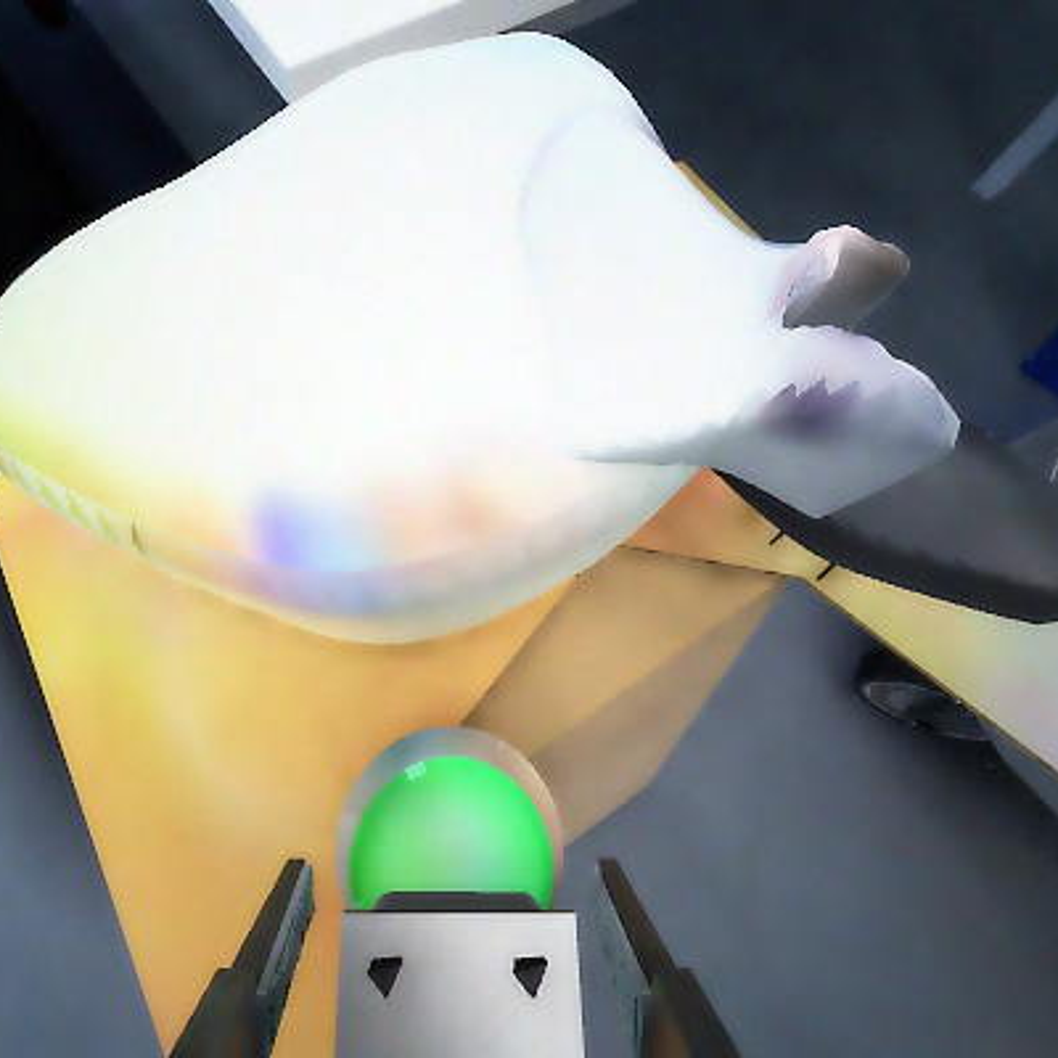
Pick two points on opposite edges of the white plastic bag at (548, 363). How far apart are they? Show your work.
Physical span ≈ 16.7 cm
Edge pixels: (538, 34), (555, 586)
Apparent span = √((555 − 538)² + (586 − 34)²) = 552 px
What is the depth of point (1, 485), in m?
0.307
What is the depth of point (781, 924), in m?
0.738
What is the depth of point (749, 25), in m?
1.340
